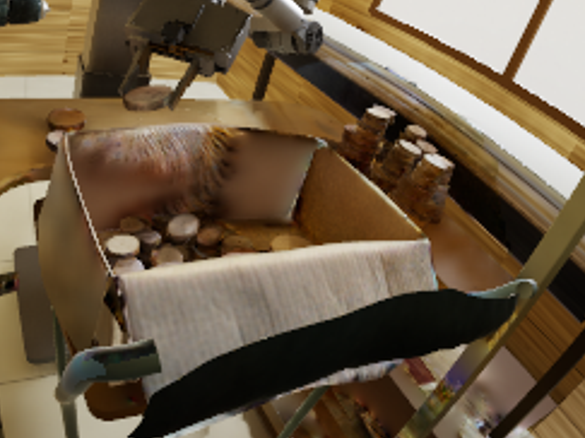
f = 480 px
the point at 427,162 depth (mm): 688
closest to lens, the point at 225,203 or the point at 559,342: point at 225,203
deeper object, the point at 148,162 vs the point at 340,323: point at 148,162
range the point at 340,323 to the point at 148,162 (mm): 385
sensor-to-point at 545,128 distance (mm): 1399
